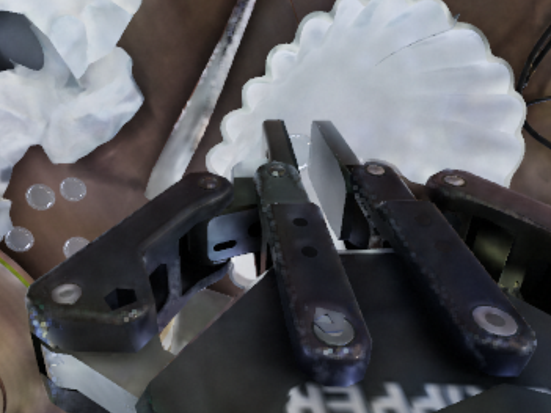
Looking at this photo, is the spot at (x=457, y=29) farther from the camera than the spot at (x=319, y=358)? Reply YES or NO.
YES
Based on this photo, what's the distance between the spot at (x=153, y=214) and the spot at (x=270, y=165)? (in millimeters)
37 mm
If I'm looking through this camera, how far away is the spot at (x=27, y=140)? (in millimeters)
241 mm
